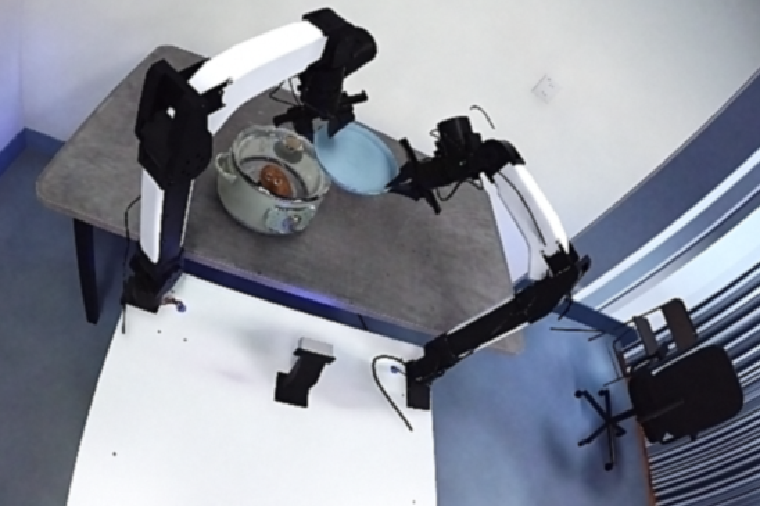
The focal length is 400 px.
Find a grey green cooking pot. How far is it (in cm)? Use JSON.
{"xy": [232, 196], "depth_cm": 83.4}
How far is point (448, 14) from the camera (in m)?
1.076
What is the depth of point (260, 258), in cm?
87.0
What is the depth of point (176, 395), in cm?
60.7
